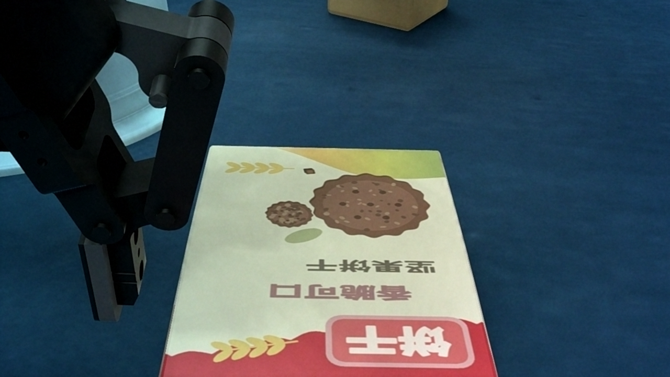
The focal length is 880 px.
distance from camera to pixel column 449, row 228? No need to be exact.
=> 33 cm.
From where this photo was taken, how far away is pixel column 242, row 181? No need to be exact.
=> 35 cm.
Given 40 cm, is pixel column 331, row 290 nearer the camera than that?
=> Yes.
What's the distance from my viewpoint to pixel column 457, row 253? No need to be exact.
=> 31 cm.
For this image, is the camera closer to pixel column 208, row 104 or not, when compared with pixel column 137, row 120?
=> Yes.
